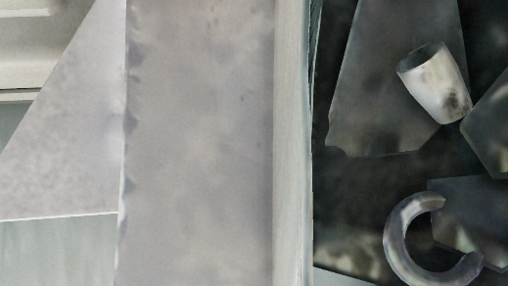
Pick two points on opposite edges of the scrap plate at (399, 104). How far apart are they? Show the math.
True span: about 3.9 cm
Opposite edges: (337, 79), (468, 79)
Apparent span = 468 - 337 = 131 px
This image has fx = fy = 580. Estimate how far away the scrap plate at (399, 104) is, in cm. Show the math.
Depth = focal length * true span / apparent span = 580 * 3.9 / 131 = 17.3 cm
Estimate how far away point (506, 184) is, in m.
0.163
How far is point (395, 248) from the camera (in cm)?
16.5
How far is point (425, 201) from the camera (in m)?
0.167
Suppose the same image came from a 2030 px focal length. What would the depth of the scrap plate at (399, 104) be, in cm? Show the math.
Depth = focal length * true span / apparent span = 2030 * 3.9 / 131 = 60.4 cm
